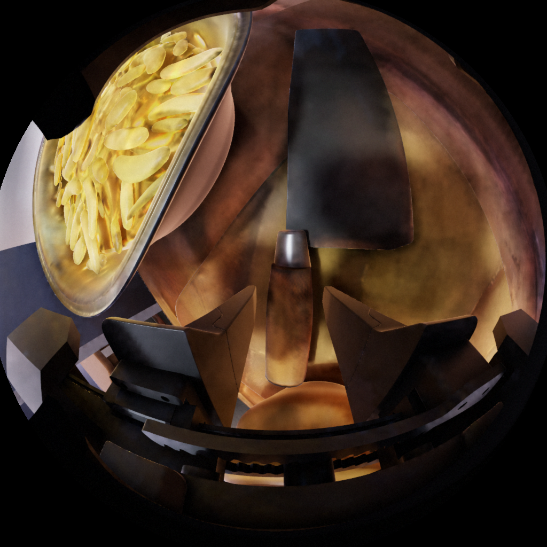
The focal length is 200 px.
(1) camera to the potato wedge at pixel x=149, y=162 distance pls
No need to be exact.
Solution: In this image, the depth of the potato wedge at pixel x=149, y=162 is roughly 7 cm.
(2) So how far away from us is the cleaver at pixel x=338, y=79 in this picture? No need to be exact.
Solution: Relative to the camera, the cleaver at pixel x=338, y=79 sits at a depth of 7 cm.
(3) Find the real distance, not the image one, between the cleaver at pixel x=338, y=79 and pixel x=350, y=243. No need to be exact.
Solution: The vector from the cleaver at pixel x=338, y=79 to pixel x=350, y=243 has a length of 11 cm.
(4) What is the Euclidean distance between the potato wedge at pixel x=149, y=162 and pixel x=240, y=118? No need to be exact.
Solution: The distance separating the potato wedge at pixel x=149, y=162 and pixel x=240, y=118 is roughly 10 cm.
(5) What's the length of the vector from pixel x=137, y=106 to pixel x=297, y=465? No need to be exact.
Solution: The actual distance between pixel x=137, y=106 and pixel x=297, y=465 is close to 19 cm.
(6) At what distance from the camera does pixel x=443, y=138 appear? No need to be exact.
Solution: Measured from the camera, pixel x=443, y=138 is 9 cm away.
